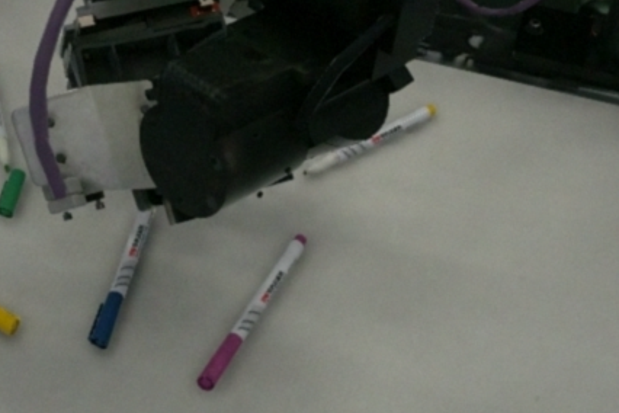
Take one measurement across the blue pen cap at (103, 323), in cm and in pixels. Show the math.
Physical size ≈ 4.1 cm
Endpoints: (96, 346), (115, 290)
Size in the image = √((115 - 96)² + (346 - 290)²) = 59 px
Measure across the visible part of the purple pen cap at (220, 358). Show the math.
Physical size ≈ 4.2 cm
Endpoints: (202, 388), (237, 334)
Size in the image = √((237 - 202)² + (388 - 334)²) = 64 px
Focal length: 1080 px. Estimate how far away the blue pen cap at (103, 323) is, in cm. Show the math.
Distance = focal length · physical size / size in the image = 1080 · 4.1 / 59 = 75.1 cm
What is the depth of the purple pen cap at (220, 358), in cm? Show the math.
Distance = focal length · physical size / size in the image = 1080 · 4.2 / 64 = 70.9 cm
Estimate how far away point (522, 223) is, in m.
0.800
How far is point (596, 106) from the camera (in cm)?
89.8
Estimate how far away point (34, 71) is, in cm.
47.0
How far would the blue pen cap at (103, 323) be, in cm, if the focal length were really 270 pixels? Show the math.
Distance = focal length · physical size / size in the image = 270 · 4.1 / 59 = 18.8 cm
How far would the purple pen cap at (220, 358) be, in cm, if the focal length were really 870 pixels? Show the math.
Distance = focal length · physical size / size in the image = 870 · 4.2 / 64 = 57.1 cm
